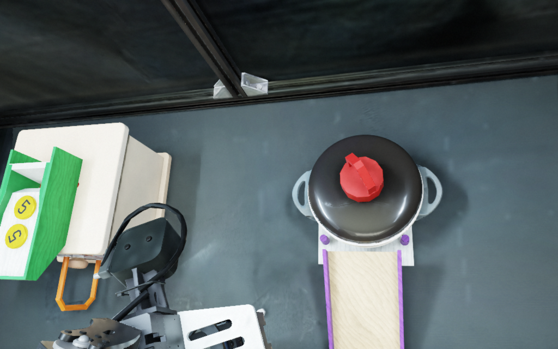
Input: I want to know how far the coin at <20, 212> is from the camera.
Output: 400 mm
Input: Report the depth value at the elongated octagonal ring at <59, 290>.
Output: 443 mm
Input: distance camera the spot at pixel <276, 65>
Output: 494 mm
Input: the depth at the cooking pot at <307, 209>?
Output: 423 mm
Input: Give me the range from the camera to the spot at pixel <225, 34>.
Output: 440 mm
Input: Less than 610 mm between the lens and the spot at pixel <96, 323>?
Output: yes
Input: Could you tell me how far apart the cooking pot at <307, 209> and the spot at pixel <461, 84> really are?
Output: 245 mm
